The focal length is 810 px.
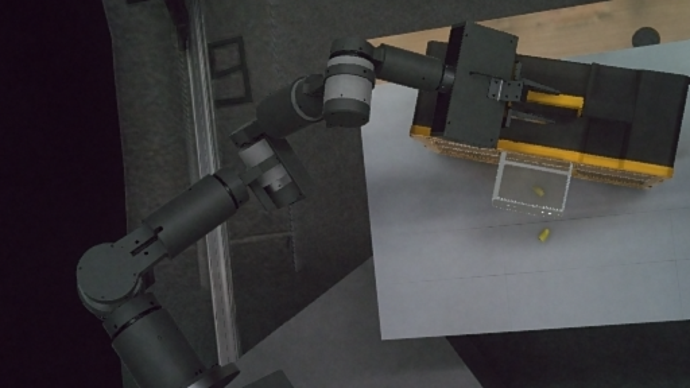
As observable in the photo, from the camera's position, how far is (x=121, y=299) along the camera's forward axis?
3.746 ft

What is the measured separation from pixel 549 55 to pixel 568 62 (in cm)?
33.2

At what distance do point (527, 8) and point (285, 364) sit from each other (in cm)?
112.6

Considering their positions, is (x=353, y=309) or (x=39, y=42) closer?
(x=353, y=309)

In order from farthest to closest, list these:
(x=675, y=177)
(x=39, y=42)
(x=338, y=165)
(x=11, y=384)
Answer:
(x=338, y=165) > (x=39, y=42) > (x=11, y=384) > (x=675, y=177)

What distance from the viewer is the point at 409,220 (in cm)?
158.0

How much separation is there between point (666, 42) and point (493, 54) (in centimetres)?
57.6

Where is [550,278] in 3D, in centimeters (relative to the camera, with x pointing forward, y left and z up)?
(150.8, -38.2, -15.7)

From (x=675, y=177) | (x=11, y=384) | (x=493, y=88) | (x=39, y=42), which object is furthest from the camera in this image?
(x=39, y=42)

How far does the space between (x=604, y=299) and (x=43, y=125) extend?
54.90 inches

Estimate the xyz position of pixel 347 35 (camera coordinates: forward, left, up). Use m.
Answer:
(2.290, -0.006, 0.447)

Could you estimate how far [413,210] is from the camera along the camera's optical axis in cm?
157.9

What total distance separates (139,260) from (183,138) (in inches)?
50.66

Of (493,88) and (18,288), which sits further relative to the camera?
(18,288)

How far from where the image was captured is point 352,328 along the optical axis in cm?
191.2

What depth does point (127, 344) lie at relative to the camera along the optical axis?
113.8 centimetres

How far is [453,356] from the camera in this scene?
1.849 metres

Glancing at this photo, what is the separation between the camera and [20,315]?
6.213 ft

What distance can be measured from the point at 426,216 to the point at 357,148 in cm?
72.4

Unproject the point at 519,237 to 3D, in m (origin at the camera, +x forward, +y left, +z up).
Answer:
(1.526, -0.328, -0.082)

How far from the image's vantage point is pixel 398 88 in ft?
5.245

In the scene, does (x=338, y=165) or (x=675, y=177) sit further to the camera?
(x=338, y=165)

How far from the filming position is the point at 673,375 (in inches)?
80.05
